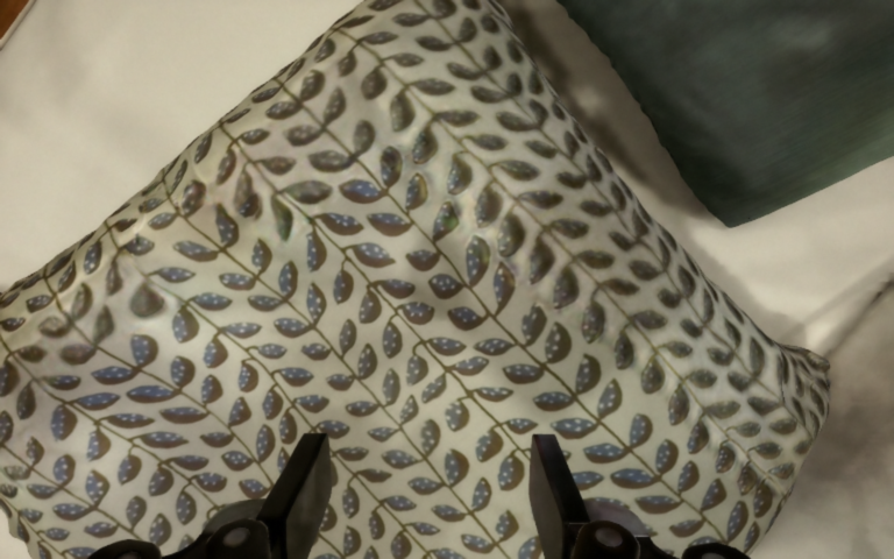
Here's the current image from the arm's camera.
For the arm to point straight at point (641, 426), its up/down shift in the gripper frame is 4 centimeters down.
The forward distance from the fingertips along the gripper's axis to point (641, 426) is 9 centimeters.
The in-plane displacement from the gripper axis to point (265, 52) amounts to 14 centimeters left and 17 centimeters up.
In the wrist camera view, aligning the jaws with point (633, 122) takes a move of 15 centimeters right and 12 centimeters up.
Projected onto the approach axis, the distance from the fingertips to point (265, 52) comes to 27 centimeters.
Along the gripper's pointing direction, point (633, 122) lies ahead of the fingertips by 25 centimeters.
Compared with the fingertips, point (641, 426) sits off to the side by 10 centimeters right.
